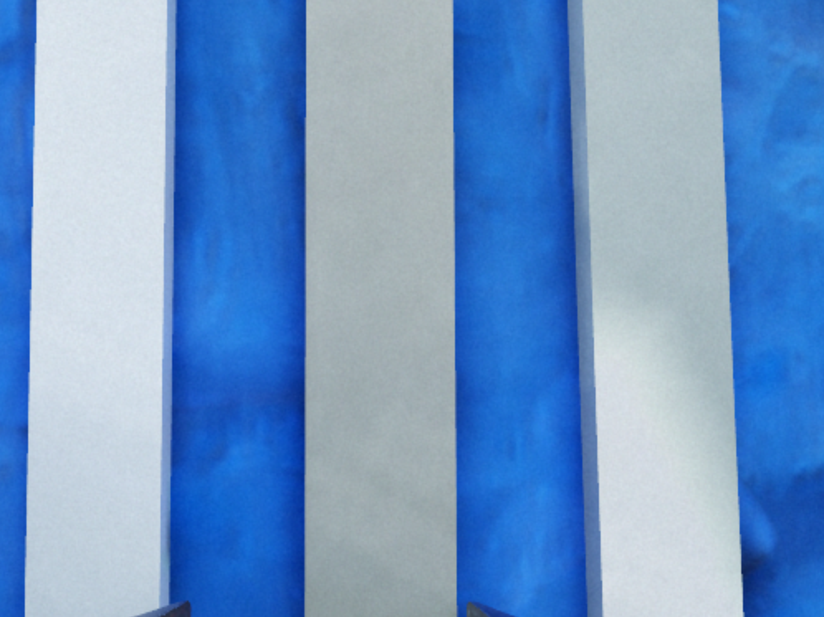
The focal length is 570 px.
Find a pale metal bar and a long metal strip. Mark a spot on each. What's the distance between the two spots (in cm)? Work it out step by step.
Pale metal bar: at (652, 490), depth ≈ 19.1 cm
Long metal strip: at (394, 333), depth ≈ 19.1 cm
Offset across the image ≈ 10.2 cm
Depth offset = 19.1 - 19.1 = 0.0 cm
Total distance = √(offset across the image² + depth offset²) = √(10.2² + 0.0²) = 10.2 cm
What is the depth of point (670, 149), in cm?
19.5
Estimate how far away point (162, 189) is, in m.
0.198
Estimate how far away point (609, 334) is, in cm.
19.3
